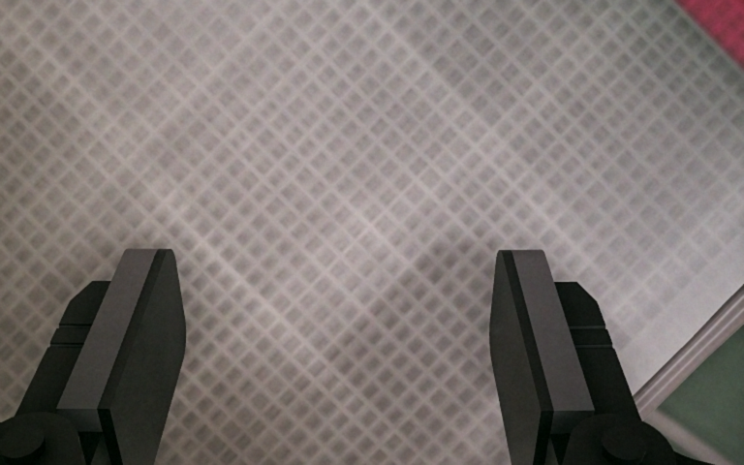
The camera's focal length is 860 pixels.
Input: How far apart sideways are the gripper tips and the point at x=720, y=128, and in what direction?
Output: 6.5 cm to the right.
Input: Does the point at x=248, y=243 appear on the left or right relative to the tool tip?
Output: Left.
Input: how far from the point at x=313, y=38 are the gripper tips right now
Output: 4.6 cm.
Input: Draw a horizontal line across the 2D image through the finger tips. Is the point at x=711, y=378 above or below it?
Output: Below.
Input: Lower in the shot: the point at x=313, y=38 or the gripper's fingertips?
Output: The gripper's fingertips.
